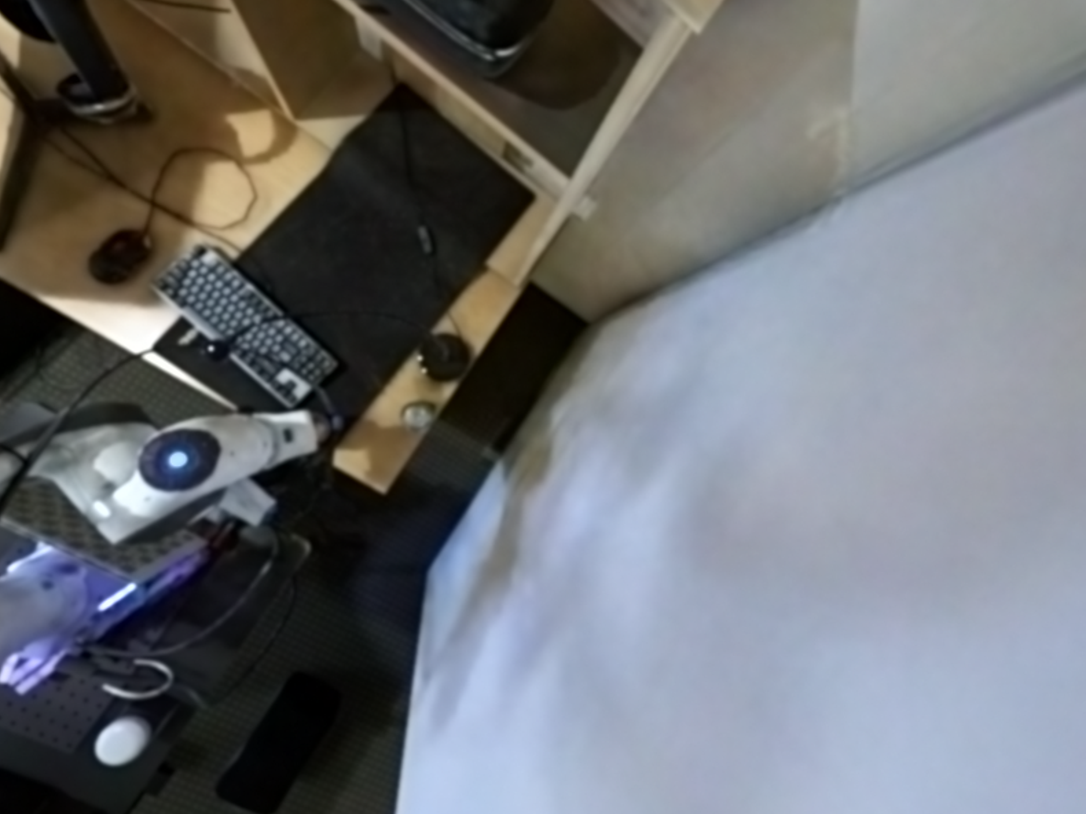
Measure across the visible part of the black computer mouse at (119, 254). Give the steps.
True span ≈ 12.5 cm
Endpoints: (95, 280), (142, 232)
Span in the image = sqrt((142 - 95)^2 + (280 - 232)^2) = 67 px
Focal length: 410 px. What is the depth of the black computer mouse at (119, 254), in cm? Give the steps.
Depth = focal length * true span / span in the image = 410 * 12.5 / 67 = 76.5 cm
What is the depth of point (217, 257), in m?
0.84
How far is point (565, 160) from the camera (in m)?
0.55
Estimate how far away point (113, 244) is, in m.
0.79
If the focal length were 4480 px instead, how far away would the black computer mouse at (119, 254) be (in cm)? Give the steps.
Depth = focal length * true span / span in the image = 4480 * 12.5 / 67 = 835.8 cm
